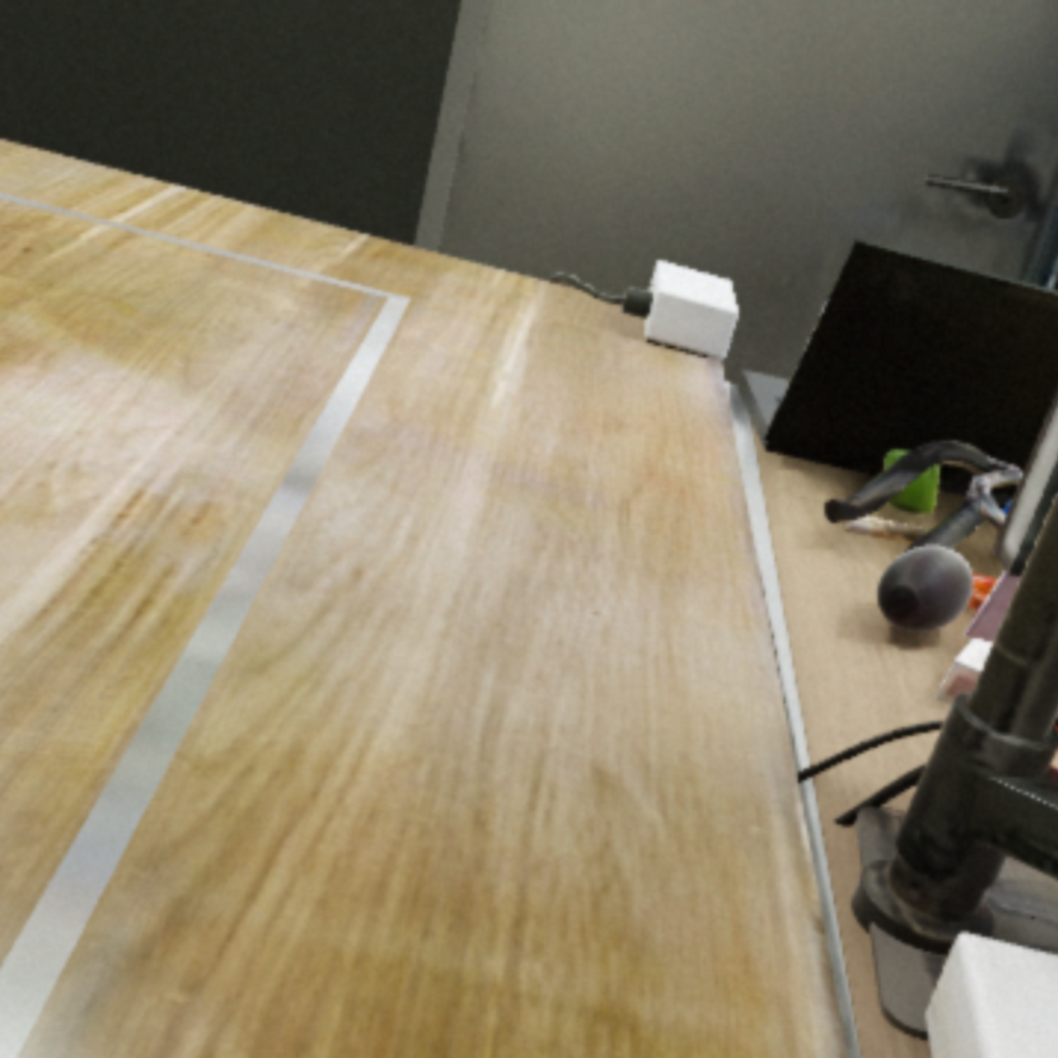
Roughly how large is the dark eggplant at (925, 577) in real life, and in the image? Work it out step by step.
Real size ≈ 5.3 cm
Opposite edges: (925, 547), (925, 631)
Size in the image = 631 − 547 = 84 px
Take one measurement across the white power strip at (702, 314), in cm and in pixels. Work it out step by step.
Real size ≈ 7.2 cm
Opposite edges: (653, 301), (735, 324)
Size in the image = √((735 − 653)² + (324 − 301)²) = 85 px
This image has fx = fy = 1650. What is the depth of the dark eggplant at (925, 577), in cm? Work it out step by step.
Depth = focal length × real size ÷ size in the image = 1650 × 5.3 ÷ 84 = 104.1 cm
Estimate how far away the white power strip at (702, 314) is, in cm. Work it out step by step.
Depth = focal length × real size ÷ size in the image = 1650 × 7.2 ÷ 85 = 139.8 cm
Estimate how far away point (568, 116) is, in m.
2.581
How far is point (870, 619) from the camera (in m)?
1.068
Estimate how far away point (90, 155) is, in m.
2.580
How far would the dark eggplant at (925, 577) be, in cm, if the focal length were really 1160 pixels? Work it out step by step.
Depth = focal length × real size ÷ size in the image = 1160 × 5.3 ÷ 84 = 73.2 cm
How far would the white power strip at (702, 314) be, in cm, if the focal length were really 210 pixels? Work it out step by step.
Depth = focal length × real size ÷ size in the image = 210 × 7.2 ÷ 85 = 17.8 cm
